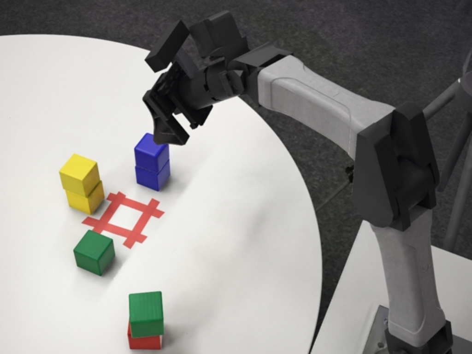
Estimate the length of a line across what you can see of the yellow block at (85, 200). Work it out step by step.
True span: about 6.8 cm
Opposite edges: (68, 205), (104, 195)
Apparent span = sqrt((104 - 68)^2 + (205 - 195)^2) = 37 px
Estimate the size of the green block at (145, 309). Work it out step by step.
True span: about 6.7 cm
Opposite edges: (144, 292), (147, 336)
Apparent span = sqrt((147 - 144)^2 + (336 - 292)^2) = 44 px
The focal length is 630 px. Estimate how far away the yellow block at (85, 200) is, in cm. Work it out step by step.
Depth = focal length * true span / apparent span = 630 * 6.8 / 37 = 115.8 cm
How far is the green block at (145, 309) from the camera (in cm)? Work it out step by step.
Depth = focal length * true span / apparent span = 630 * 6.7 / 44 = 95.9 cm
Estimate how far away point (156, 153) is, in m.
1.146
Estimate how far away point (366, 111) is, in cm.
73.9
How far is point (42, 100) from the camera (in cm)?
136.9
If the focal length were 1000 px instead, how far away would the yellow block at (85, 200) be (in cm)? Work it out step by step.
Depth = focal length * true span / apparent span = 1000 * 6.8 / 37 = 183.8 cm
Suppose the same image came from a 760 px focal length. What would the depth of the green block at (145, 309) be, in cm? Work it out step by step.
Depth = focal length * true span / apparent span = 760 * 6.7 / 44 = 115.7 cm
